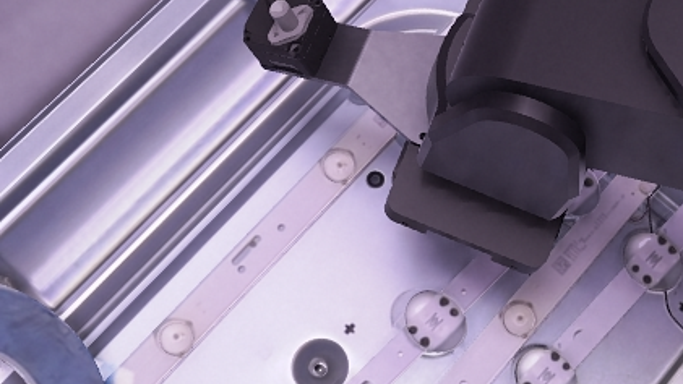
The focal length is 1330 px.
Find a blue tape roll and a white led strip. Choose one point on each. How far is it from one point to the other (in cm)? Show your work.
Blue tape roll: at (60, 368), depth ≈ 55.2 cm
White led strip: at (190, 326), depth ≈ 57.7 cm
Gap in the image plane ≈ 4.9 cm
Depth gap = 57.7 - 55.2 = 2.5 cm
Straight-line distance = √(gap in the image plane² + depth gap²) = √(4.9² + 2.5²) = 5.5 cm
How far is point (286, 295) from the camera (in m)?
0.59
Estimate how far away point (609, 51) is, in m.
0.41
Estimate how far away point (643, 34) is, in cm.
39.5
